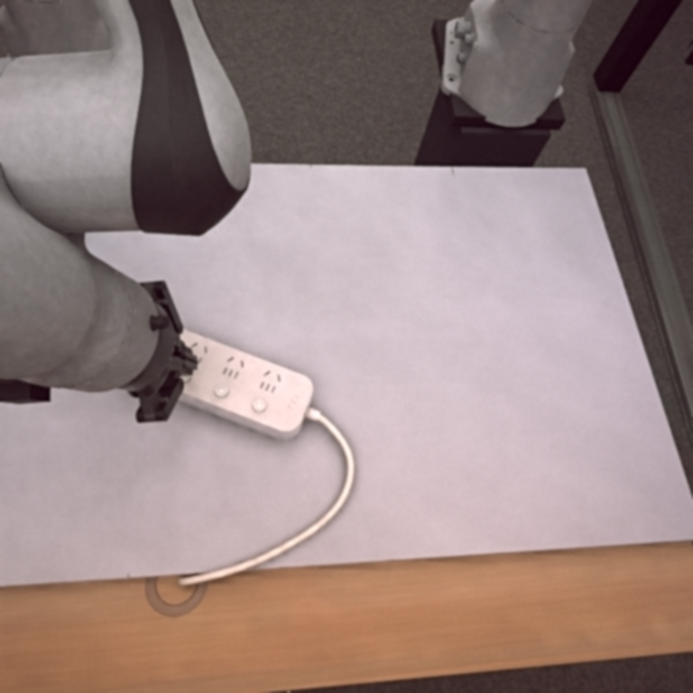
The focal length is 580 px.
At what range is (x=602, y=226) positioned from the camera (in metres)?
0.803

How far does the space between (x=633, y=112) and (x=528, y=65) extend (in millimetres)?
1442

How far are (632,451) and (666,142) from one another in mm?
1635

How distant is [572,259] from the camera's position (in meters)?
0.774

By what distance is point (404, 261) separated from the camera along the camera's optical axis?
2.433 feet

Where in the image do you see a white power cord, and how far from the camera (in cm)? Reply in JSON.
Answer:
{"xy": [229, 570], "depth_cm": 56.1}

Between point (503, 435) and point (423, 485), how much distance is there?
113 millimetres

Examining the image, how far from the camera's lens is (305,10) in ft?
6.394

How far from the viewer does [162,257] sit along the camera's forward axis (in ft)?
2.296

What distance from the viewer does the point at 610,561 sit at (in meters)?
0.635

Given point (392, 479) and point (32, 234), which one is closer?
point (32, 234)

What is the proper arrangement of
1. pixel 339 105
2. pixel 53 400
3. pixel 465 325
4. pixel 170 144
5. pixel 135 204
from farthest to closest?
pixel 339 105, pixel 465 325, pixel 53 400, pixel 135 204, pixel 170 144

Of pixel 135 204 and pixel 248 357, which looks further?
pixel 248 357

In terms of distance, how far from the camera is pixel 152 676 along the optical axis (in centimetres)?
53.8

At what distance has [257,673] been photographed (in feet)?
1.802

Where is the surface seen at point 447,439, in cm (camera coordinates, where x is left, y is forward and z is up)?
(-11.2, 65.0, -10.4)

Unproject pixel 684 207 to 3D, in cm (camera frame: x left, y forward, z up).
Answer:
(-104.4, 179.6, 42.8)

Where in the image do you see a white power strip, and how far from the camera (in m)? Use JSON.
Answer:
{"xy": [231, 374], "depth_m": 0.616}

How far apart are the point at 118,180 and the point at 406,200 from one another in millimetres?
539
